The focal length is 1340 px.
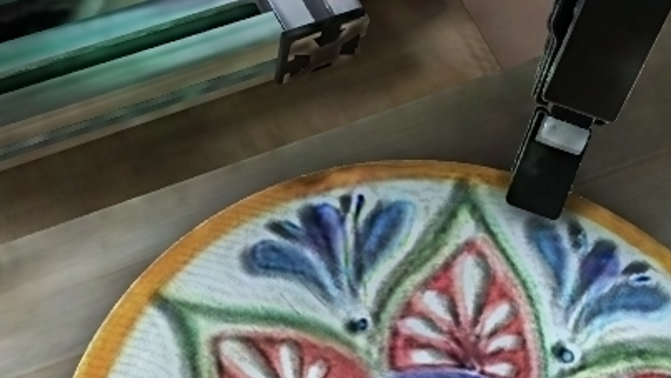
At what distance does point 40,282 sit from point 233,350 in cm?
7.4

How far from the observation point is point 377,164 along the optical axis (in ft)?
1.65

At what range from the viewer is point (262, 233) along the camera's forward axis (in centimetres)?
48.4

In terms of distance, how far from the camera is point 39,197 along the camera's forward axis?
0.57 meters

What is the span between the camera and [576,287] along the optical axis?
0.49 m

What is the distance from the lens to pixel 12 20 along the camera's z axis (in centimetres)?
60.6

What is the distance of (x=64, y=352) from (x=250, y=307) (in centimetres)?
6.6

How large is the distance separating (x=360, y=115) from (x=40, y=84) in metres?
0.14

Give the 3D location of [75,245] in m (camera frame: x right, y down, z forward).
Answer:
(-0.093, 0.020, 0.489)

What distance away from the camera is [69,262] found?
0.49 m

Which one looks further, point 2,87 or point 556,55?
point 2,87

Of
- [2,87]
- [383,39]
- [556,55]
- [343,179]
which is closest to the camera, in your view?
[556,55]

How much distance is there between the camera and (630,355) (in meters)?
0.49

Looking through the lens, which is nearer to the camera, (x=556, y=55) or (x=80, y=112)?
(x=556, y=55)

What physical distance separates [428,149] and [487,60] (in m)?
0.12

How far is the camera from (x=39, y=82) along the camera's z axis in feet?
1.86

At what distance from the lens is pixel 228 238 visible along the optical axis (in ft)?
1.58

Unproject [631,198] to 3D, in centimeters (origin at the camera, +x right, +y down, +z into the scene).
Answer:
(11.9, 0.4, 53.5)

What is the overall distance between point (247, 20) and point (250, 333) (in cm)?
17.3

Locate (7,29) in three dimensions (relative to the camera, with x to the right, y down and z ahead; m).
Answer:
(-0.144, -0.070, 0.604)

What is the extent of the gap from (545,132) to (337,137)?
88mm

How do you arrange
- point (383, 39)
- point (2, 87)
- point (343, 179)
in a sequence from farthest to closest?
1. point (383, 39)
2. point (2, 87)
3. point (343, 179)

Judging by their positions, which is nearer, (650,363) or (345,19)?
(650,363)
